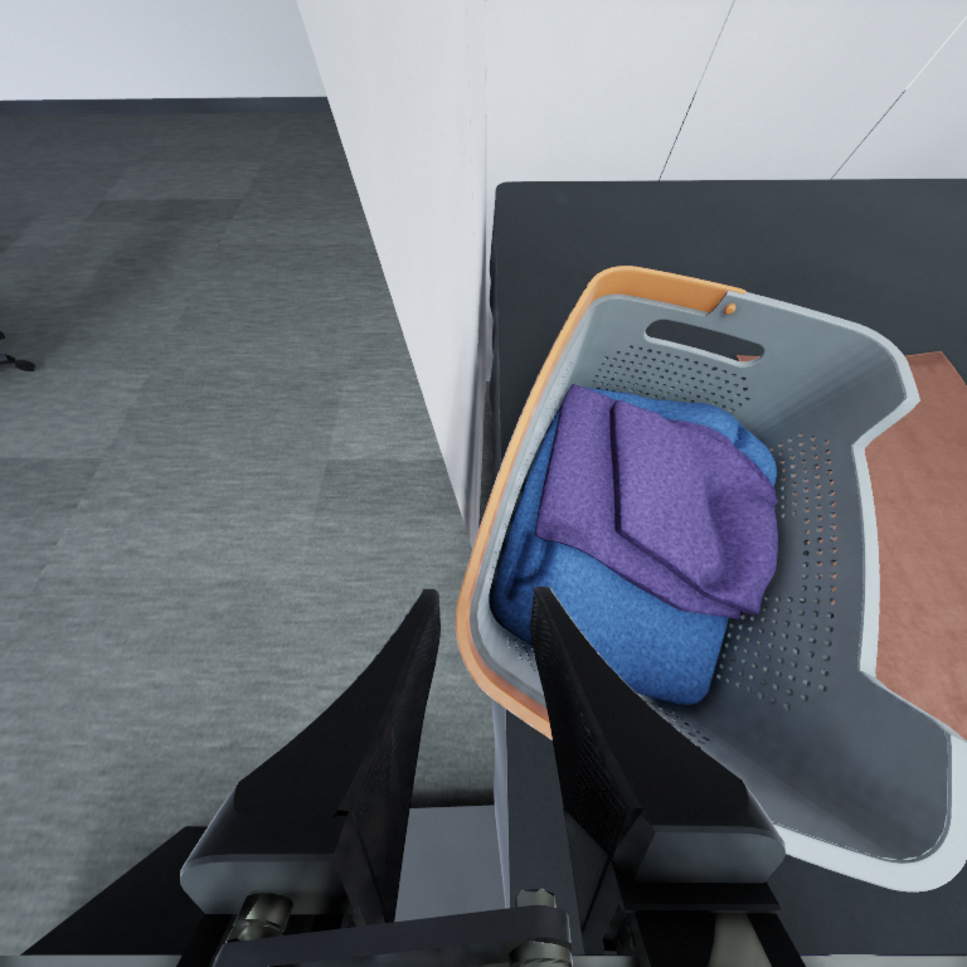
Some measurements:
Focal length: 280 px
the purple towel at column 699, row 497 side relative to gripper (left/right) - Right.
L/R of the spot at column 723, row 700 w.r.t. gripper - Right.
Euclidean distance to the spot at column 592, row 412 from fingertips - 302 millimeters.
lateral gap from the jaws to the spot at column 432, row 399 - 34 millimeters left.
forward distance from the jaw tips along the approach axis to the purple towel at column 699, row 497 - 175 millimeters.
jaw tips to the spot at column 723, row 700 forward along the approach axis - 78 millimeters.
